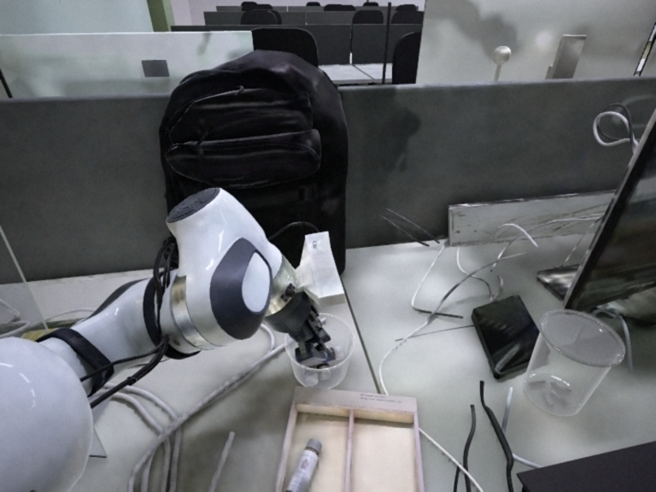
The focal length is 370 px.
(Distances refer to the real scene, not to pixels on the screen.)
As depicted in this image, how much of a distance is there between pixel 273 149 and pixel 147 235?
43.1cm

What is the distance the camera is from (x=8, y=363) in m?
0.190

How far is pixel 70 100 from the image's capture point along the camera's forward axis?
684 mm

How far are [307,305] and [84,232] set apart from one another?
59.8 cm

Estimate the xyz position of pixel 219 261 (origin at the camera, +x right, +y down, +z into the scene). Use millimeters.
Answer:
(-112, 16, 384)

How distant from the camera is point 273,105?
0.608 meters

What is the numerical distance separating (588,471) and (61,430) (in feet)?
1.949

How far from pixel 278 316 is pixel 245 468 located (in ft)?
0.729

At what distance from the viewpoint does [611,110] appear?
904mm

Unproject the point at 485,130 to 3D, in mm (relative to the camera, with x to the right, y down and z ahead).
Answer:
(367, -269, 873)

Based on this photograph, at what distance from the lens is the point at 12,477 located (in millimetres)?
166

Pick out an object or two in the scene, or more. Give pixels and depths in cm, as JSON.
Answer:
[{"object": "black box", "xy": [509, 338], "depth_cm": 69.7}, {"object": "white cables", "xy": [247, 370], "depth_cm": 64.9}, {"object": "small bottle", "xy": [307, 455], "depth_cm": 51.8}, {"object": "clear container", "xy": [542, 382], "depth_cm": 58.2}]

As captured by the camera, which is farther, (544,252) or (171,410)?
(544,252)

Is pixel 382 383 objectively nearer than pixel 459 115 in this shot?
Yes

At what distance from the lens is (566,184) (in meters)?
1.008

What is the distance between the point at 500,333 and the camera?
0.707 meters

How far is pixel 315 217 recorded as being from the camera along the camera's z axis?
741mm

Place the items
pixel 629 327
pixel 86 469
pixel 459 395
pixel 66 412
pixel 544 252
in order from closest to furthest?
pixel 66 412 < pixel 86 469 < pixel 459 395 < pixel 629 327 < pixel 544 252
